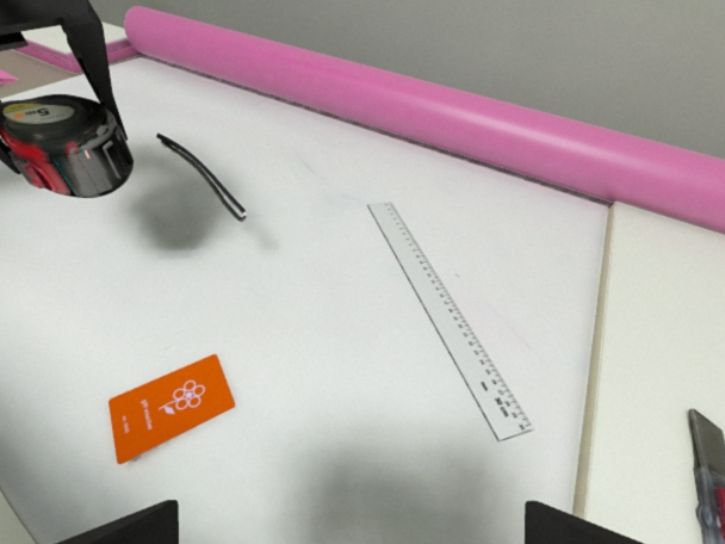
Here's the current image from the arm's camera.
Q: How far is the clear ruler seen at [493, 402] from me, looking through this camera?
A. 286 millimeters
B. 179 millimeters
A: A
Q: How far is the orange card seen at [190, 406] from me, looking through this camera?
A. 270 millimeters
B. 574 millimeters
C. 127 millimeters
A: A
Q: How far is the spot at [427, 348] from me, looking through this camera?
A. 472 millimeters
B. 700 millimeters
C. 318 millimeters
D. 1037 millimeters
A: C
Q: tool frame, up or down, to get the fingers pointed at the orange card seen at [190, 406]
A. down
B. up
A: A
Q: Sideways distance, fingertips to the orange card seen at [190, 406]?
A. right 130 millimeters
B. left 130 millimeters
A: B
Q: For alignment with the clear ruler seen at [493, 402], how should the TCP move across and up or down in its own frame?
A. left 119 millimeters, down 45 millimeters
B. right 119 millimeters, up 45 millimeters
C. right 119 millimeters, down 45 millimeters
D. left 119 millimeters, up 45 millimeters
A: C
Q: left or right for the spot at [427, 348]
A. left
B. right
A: B
